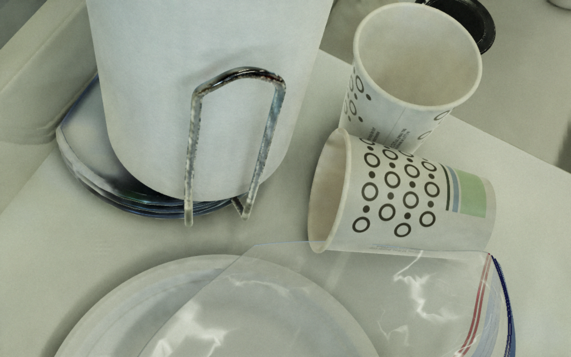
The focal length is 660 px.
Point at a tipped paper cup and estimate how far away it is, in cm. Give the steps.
Location: (430, 212)
Opposite edges: (311, 189), (493, 189)
Span in pixels = 493 - 311 = 182 px
Actual span: about 13.4 cm
Depth = focal length * actual span / span in pixels = 660 * 13.4 / 182 = 48.6 cm
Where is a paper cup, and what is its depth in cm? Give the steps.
Location: (384, 96)
Opposite edges: (353, 59), (471, 96)
Span in pixels = sqrt((471 - 353)^2 + (96 - 59)^2) = 124 px
Actual span: about 8.1 cm
Depth = focal length * actual span / span in pixels = 660 * 8.1 / 124 = 43.1 cm
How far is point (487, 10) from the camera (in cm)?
86.2
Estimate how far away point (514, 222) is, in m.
0.53
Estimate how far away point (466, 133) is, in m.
0.56
